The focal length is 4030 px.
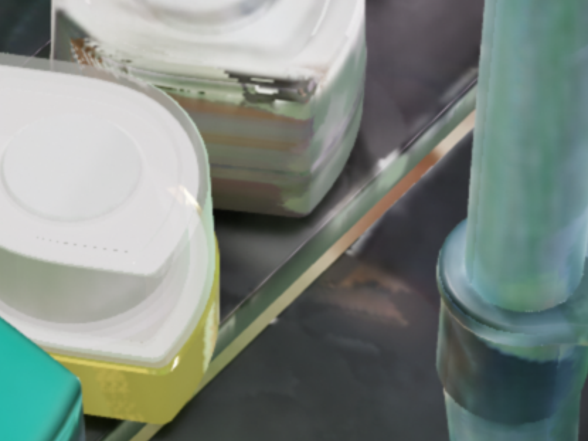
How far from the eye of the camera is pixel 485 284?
58.5 cm

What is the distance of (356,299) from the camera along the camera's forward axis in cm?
69.1

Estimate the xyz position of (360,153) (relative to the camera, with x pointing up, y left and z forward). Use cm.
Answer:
(1.2, -1.2, 71.1)

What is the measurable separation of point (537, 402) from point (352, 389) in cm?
8.3

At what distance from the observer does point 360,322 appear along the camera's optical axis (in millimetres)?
688

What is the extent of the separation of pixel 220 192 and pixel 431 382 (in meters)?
0.05

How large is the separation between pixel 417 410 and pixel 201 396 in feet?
0.12

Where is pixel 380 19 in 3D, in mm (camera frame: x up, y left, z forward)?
(36, -16, 732)

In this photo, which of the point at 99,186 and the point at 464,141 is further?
the point at 464,141

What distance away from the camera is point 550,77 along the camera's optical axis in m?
0.55

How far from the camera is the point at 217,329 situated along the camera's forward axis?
68.2 centimetres

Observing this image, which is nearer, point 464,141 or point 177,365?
point 177,365

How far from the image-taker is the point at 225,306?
2.262 feet

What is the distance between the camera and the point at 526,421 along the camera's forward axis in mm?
603

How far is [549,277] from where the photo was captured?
581mm

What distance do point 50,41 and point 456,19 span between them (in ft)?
0.24

